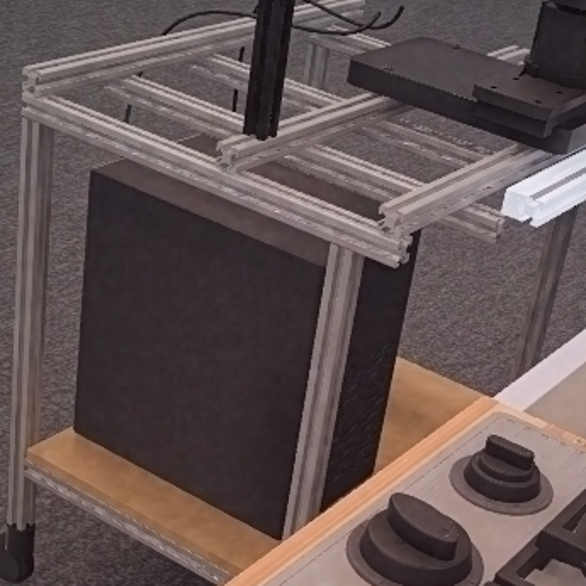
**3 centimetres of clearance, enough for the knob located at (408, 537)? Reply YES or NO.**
NO

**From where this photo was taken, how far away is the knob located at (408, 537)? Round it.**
The camera sees the knob located at (408, 537) at a depth of 55 centimetres.

